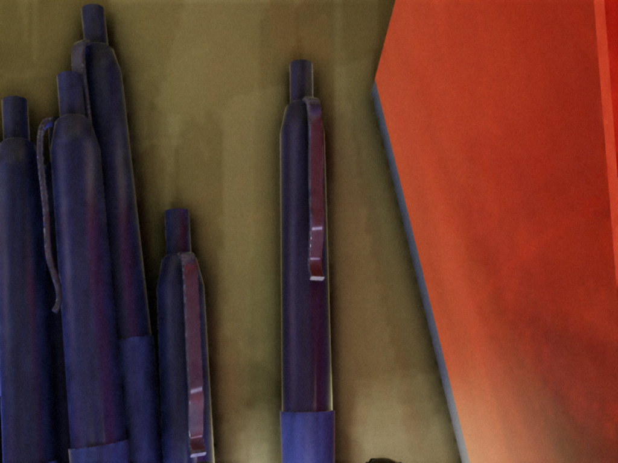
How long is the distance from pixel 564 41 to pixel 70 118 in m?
0.119

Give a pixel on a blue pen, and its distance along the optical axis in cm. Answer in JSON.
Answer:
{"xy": [302, 228], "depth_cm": 15.6}

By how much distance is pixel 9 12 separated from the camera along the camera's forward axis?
0.584ft

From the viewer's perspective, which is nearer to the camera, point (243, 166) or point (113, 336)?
point (113, 336)

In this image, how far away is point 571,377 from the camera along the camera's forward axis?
0.083 metres

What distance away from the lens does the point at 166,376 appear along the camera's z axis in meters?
0.149

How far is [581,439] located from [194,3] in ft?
0.480

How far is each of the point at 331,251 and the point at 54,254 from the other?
66mm

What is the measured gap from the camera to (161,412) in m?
0.150

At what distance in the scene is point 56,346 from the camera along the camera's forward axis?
5.88 inches

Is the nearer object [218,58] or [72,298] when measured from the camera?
[72,298]

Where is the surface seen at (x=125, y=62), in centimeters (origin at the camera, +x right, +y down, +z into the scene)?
(-4.9, -4.5, 17.6)

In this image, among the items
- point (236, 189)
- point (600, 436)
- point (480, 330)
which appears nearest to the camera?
point (600, 436)

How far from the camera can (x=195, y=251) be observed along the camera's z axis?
165 millimetres

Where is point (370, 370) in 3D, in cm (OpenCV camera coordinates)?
(1.5, 3.4, 16.0)

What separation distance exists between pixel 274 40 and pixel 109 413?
0.104 meters

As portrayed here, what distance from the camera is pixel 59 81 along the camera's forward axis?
158 millimetres

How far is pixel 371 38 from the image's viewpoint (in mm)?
178
